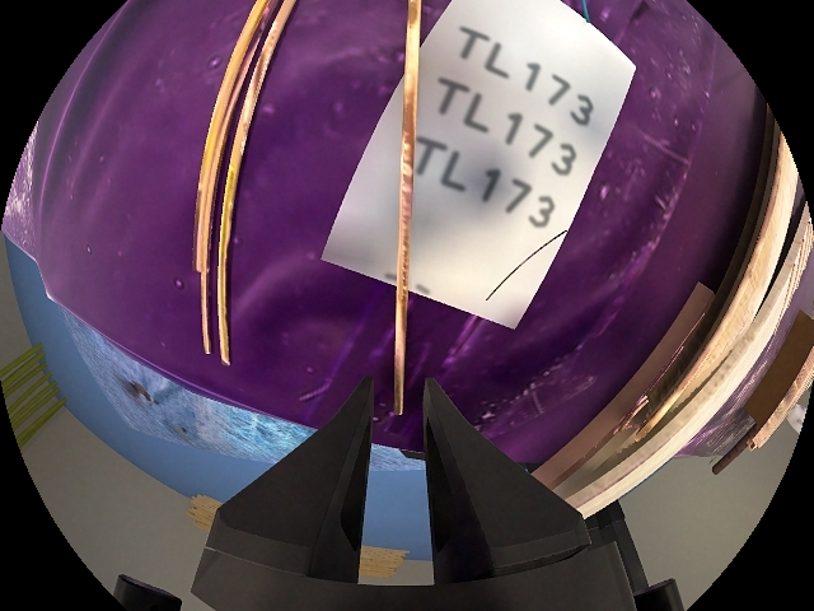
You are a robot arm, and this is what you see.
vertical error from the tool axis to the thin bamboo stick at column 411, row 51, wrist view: up by 114 mm
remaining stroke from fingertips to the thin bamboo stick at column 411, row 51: 7 mm
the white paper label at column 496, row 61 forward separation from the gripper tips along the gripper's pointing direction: 10 mm
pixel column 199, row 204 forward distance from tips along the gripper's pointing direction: 8 mm
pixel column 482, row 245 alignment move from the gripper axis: right by 28 mm, then up by 54 mm
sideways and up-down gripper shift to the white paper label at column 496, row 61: right by 30 mm, then up by 114 mm
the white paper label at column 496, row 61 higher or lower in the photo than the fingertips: higher
